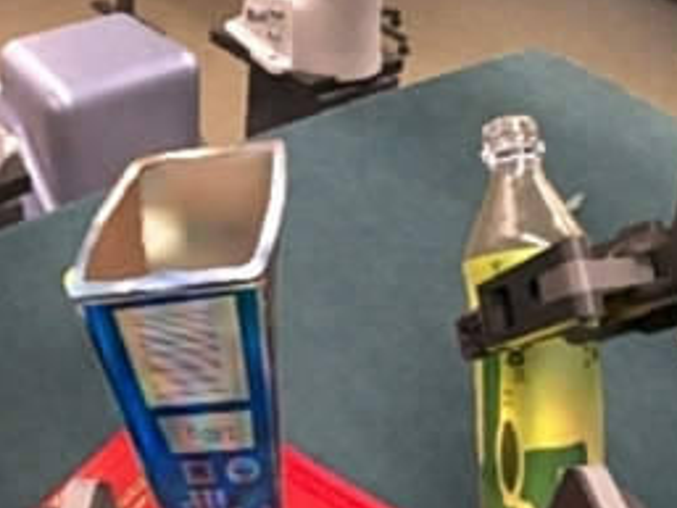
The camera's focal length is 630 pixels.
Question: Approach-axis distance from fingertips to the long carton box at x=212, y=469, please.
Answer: 5.5 centimetres

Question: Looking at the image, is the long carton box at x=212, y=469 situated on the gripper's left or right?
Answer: left

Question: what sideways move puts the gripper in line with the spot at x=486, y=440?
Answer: right by 8.1 centimetres

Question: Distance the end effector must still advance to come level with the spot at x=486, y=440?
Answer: 11.0 centimetres

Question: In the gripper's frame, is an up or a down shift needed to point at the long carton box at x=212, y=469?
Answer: down

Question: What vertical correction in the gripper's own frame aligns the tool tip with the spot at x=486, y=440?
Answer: down by 9.9 centimetres

